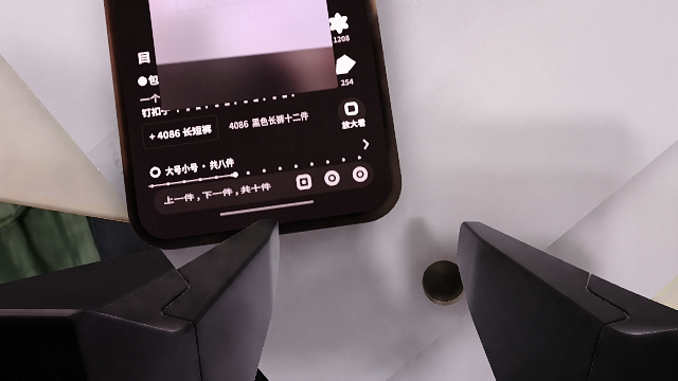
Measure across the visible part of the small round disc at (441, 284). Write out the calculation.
Actual span ≈ 1.5 cm
Endpoints: (436, 261), (447, 305)
Apparent span = √((447 - 436)² + (305 - 261)²) = 45 px
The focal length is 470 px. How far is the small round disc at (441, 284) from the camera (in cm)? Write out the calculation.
Distance from the camera = focal length × actual span / apparent span = 470 × 1.5 / 45 = 15.7 cm
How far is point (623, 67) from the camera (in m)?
0.151
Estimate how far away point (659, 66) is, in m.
0.150
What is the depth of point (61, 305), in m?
0.325
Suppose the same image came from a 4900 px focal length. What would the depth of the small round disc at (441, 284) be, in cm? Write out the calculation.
Distance from the camera = focal length × actual span / apparent span = 4900 × 1.5 / 45 = 163.3 cm
